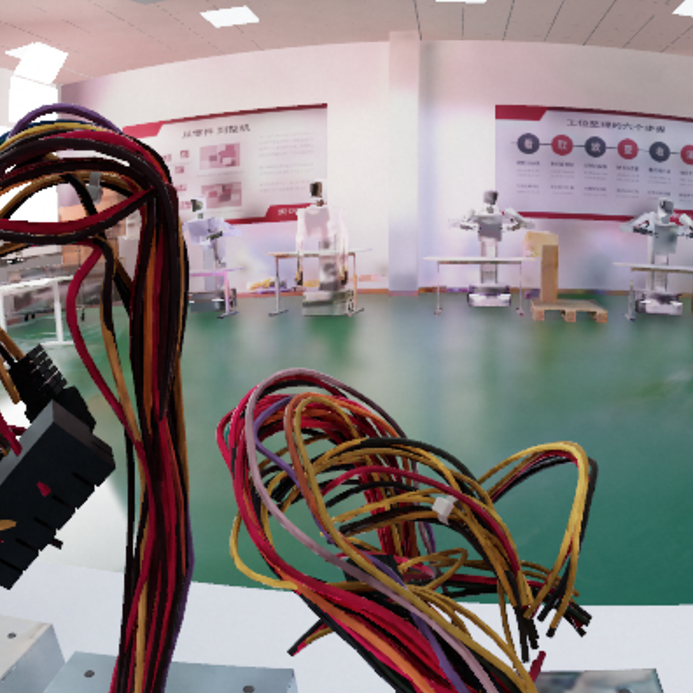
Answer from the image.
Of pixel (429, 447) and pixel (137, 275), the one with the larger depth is pixel (429, 447).
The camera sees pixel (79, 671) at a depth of 190mm.
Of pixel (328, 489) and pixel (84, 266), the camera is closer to pixel (84, 266).
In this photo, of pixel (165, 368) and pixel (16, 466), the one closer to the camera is pixel (16, 466).
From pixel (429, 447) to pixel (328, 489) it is 38mm.
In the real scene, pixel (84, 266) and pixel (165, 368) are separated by 36mm, point to point.
